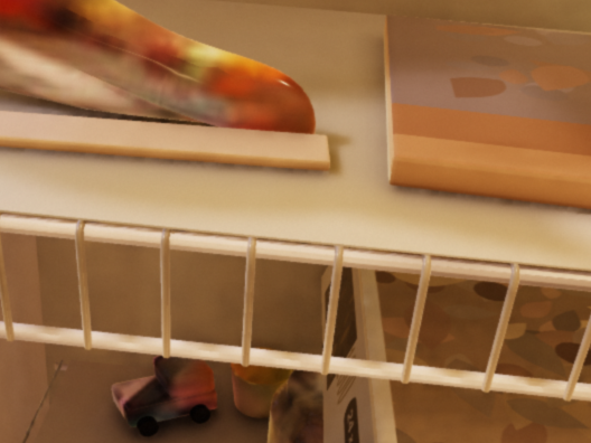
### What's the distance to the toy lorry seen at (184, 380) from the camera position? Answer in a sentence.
From where the picture was taken, the toy lorry seen at (184, 380) is about 560 mm away.

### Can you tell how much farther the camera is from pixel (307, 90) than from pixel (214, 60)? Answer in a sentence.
In this image, pixel (307, 90) is behind pixel (214, 60) by roughly 71 mm.

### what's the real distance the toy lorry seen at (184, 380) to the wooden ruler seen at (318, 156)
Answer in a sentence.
The actual distance between the toy lorry seen at (184, 380) and the wooden ruler seen at (318, 156) is close to 324 mm.

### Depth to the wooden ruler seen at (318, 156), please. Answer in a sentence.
The distance between the lens and the wooden ruler seen at (318, 156) is 279 mm.

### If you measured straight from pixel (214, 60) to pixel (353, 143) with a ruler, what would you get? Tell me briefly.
The straight-line distance between pixel (214, 60) and pixel (353, 143) is 60 mm.

